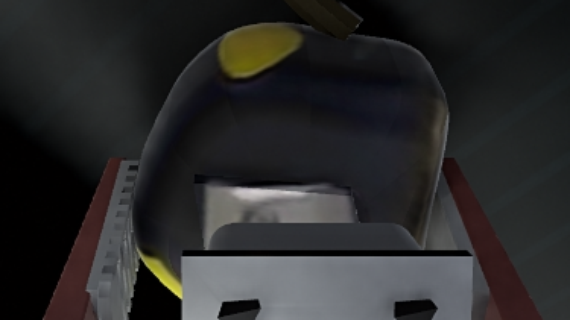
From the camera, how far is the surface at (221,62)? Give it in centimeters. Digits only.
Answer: 14.0
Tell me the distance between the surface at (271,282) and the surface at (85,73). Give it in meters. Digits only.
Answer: 0.122
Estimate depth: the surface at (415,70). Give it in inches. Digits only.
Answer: 5.7
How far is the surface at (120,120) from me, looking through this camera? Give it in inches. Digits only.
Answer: 7.2
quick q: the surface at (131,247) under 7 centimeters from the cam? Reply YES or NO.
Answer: NO
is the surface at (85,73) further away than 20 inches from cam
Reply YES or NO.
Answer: NO
